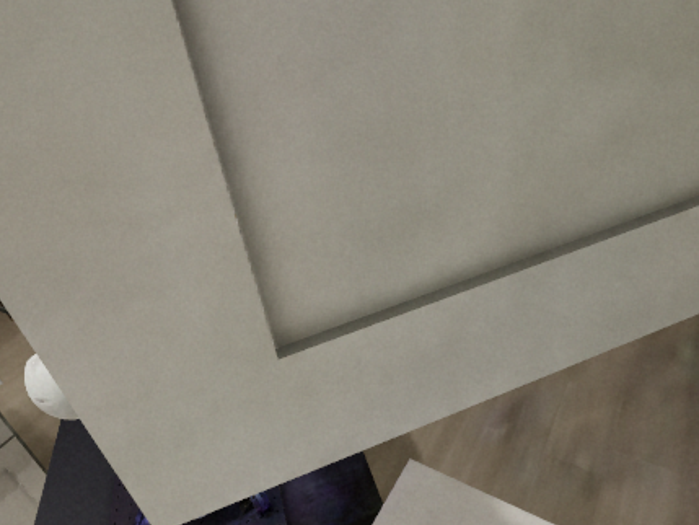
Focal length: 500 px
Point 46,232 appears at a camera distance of 103 millimetres.
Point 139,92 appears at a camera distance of 98 millimetres.
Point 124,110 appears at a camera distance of 98 millimetres.
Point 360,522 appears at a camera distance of 786 millimetres.
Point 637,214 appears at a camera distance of 182 millimetres.
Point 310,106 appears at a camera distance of 118 millimetres.
